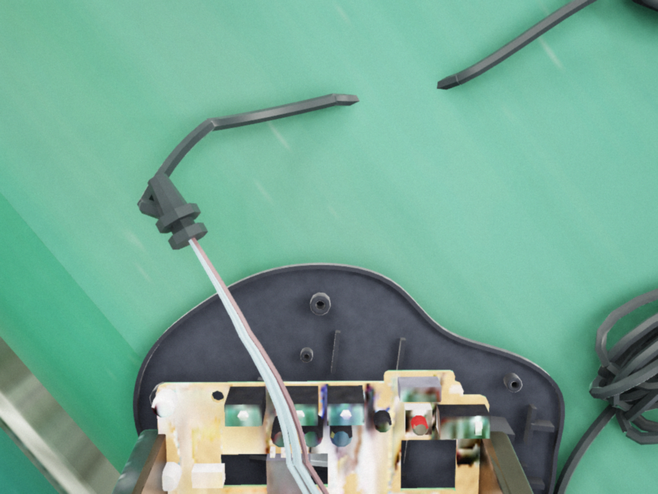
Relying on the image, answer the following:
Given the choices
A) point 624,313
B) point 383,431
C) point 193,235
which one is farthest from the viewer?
point 624,313

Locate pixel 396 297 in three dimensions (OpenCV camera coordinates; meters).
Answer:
(0.017, 0.013, 0.189)

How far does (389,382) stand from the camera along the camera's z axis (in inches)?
6.53

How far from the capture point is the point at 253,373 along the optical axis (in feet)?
0.631

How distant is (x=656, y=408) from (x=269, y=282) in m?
0.104

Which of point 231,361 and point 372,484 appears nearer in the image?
point 372,484

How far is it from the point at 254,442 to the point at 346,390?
0.084ft

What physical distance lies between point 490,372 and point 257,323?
2.45 inches

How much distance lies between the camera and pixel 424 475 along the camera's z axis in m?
0.196

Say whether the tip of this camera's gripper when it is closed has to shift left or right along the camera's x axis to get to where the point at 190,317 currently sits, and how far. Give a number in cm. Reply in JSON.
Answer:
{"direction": "left", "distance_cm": 3.5}

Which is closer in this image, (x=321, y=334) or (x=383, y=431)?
(x=383, y=431)

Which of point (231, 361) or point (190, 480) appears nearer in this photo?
point (190, 480)

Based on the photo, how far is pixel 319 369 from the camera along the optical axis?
19.2 cm

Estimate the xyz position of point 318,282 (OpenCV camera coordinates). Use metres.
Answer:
(-0.003, 0.009, 0.189)

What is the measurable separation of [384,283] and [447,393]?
0.035m

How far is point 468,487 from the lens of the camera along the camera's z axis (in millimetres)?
171

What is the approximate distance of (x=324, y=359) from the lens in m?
0.192

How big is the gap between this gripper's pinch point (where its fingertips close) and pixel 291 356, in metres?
0.024

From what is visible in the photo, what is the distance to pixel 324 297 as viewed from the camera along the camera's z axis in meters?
0.185

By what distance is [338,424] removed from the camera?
0.157 metres

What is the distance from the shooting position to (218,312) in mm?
190

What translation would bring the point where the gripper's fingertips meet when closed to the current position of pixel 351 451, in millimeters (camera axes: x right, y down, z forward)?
(7, -3, -15)

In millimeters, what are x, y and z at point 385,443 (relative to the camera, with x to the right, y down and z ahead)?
(13, 45, 169)

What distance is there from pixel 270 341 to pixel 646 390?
95 millimetres

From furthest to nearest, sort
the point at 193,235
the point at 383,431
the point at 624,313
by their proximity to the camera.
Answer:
the point at 624,313, the point at 383,431, the point at 193,235

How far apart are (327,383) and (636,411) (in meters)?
0.081
